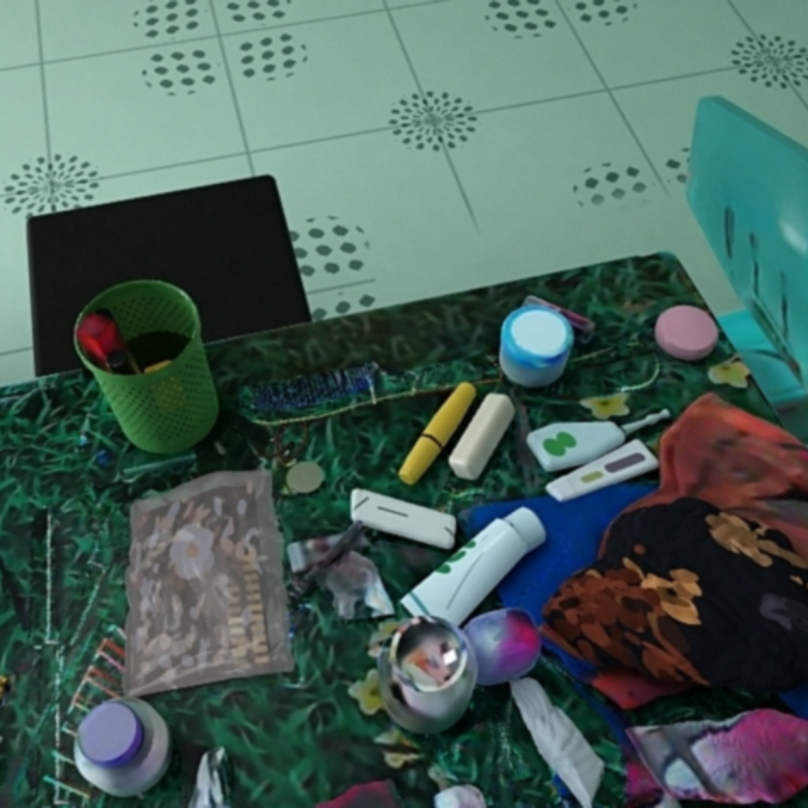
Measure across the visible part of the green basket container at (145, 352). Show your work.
Actual size ≈ 12.7 cm
Opposite edges: (112, 287), (201, 440)
Size in the image = √((201 - 112)² + (440 - 287)²) = 177 px
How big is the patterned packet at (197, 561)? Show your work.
Actual size ≈ 14.8 cm
Opposite edges: (190, 479), (209, 684)
Size in the image = √((209 - 190)² + (684 - 479)²) = 206 px
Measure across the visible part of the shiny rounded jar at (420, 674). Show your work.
Actual size ≈ 5.7 cm
Opposite edges: (379, 674), (476, 674)
Size in the image = 476 - 379 = 97 px
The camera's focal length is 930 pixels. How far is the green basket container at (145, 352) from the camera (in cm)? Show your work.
Distance = focal length × actual size / size in the image = 930 × 12.7 / 177 = 66.7 cm
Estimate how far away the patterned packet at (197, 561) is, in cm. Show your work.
Distance = focal length × actual size / size in the image = 930 × 14.8 / 206 = 66.8 cm
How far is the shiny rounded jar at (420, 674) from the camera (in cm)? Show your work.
Distance = focal length × actual size / size in the image = 930 × 5.7 / 97 = 54.6 cm
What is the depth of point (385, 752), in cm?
57.6
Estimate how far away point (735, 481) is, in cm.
65.6
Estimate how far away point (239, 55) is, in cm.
209.5
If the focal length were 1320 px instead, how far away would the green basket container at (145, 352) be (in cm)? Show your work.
Distance = focal length × actual size / size in the image = 1320 × 12.7 / 177 = 94.7 cm
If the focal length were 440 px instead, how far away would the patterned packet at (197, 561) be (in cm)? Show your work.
Distance = focal length × actual size / size in the image = 440 × 14.8 / 206 = 31.6 cm
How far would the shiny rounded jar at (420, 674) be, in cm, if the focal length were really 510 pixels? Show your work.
Distance = focal length × actual size / size in the image = 510 × 5.7 / 97 = 30.0 cm
